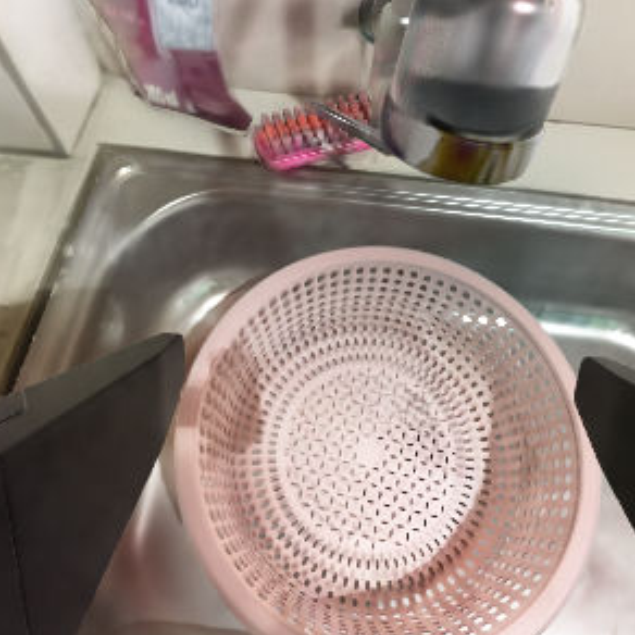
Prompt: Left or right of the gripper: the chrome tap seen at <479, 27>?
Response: right

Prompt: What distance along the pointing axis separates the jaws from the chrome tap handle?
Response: approximately 212 millimeters

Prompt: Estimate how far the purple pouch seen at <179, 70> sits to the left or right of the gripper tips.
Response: left: 130 millimeters

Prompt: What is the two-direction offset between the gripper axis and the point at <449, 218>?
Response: right: 80 millimeters and down: 43 millimeters

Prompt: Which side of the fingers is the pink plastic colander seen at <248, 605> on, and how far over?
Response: left: 57 millimeters

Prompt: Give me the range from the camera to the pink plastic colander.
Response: approximately 304 millimeters

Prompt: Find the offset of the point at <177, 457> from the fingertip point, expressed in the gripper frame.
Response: left: 110 millimeters, down: 171 millimeters and forward: 189 millimeters

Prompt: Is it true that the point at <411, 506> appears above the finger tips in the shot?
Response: no

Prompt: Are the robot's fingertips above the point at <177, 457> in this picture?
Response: yes

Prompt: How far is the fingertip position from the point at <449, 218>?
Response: approximately 332 millimeters

